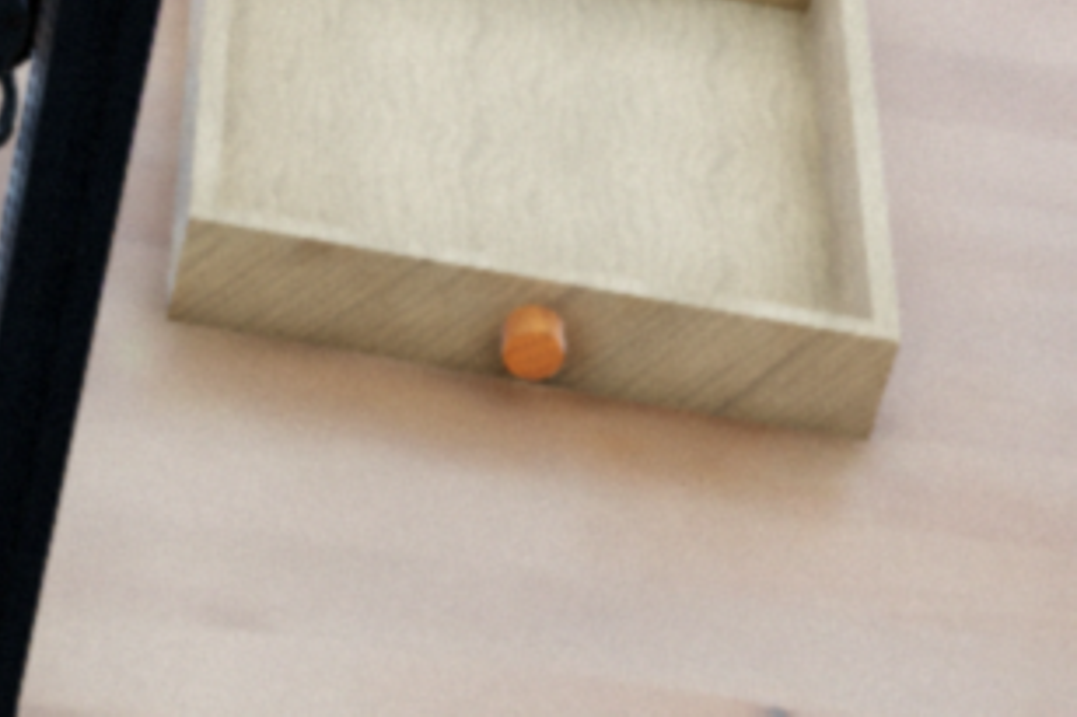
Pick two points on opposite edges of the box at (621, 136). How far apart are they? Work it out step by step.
Real span ≈ 22.0 cm
Edges: (186, 61), (884, 182)
Span in the image = √((884 - 186)² + (182 - 61)²) = 708 px
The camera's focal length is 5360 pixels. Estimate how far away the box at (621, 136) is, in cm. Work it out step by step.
Distance from the camera = focal length · real span / span in the image = 5360 · 22.0 / 708 = 166.6 cm
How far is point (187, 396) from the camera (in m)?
1.58
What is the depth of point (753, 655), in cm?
152.9
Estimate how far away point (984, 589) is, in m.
1.57
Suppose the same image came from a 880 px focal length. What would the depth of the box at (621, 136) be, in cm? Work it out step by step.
Distance from the camera = focal length · real span / span in the image = 880 · 22.0 / 708 = 27.3 cm
